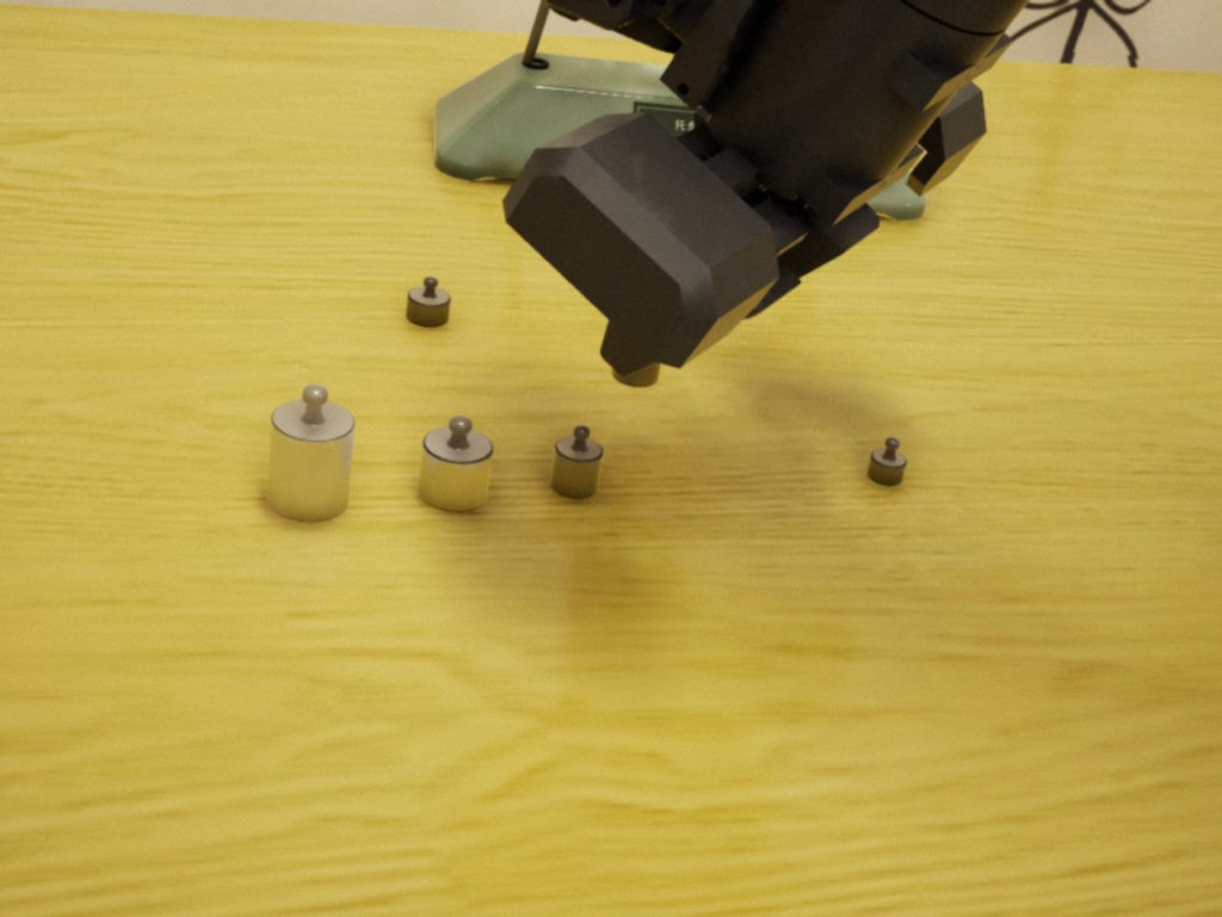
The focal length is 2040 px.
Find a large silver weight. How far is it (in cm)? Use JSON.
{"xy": [304, 459], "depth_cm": 56.2}
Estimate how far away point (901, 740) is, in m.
0.524
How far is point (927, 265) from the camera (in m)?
0.783
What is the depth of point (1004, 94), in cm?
96.6
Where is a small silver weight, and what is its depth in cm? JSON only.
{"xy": [890, 472], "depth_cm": 63.1}
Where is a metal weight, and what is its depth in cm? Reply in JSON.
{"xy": [420, 303], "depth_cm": 67.9}
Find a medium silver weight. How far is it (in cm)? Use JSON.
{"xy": [462, 484], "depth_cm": 58.3}
